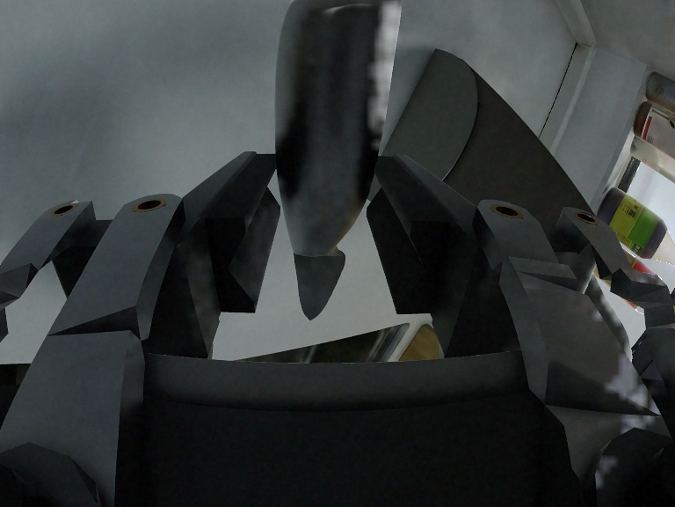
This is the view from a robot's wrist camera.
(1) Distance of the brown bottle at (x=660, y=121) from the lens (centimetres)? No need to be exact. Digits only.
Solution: 31
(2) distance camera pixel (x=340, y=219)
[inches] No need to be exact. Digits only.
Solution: 5
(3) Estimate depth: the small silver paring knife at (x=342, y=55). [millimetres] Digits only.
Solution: 61
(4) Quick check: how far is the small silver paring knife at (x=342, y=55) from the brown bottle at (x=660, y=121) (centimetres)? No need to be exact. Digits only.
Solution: 59
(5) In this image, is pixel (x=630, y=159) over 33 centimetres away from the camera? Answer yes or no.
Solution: yes
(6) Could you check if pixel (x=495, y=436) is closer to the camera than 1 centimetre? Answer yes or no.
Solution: no
